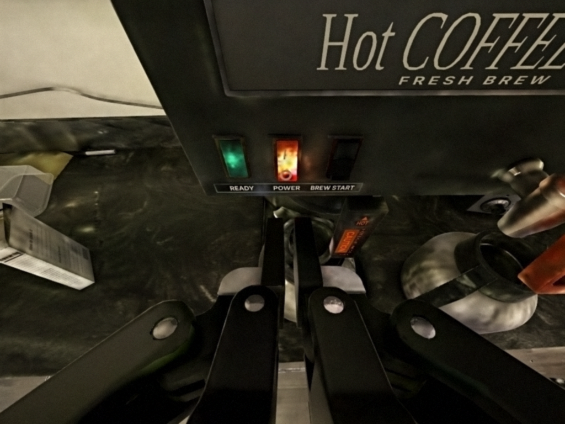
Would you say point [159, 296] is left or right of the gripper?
left

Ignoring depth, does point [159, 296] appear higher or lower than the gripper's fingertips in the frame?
lower

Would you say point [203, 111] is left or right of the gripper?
left

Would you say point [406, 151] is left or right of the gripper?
right

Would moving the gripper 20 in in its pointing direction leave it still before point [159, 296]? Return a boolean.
false

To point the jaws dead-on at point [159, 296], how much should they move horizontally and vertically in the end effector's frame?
left 252 mm / down 298 mm

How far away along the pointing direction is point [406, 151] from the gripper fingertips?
around 32 mm

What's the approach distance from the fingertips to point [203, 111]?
around 22 mm

